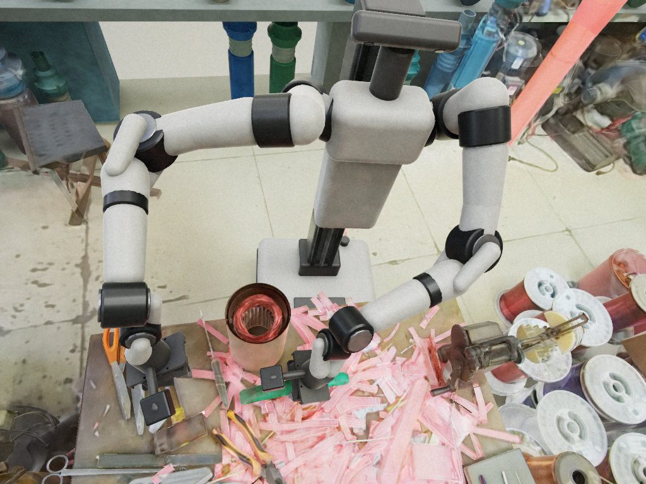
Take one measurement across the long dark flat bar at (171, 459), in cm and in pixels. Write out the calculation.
Actual size ~ 23.1 cm
Opposite edges: (97, 460), (222, 459)
Size in pixels = sqrt((222 - 97)**2 + (460 - 459)**2) = 125 px
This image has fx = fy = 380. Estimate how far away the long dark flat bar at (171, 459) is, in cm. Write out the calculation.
Depth = focal length * actual size / size in pixels = 380 * 23.1 / 125 = 70.2 cm
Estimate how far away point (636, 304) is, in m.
1.363
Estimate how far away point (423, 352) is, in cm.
94.2
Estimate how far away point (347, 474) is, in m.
0.778
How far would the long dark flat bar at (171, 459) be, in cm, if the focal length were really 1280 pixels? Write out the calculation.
Depth = focal length * actual size / size in pixels = 1280 * 23.1 / 125 = 236.5 cm
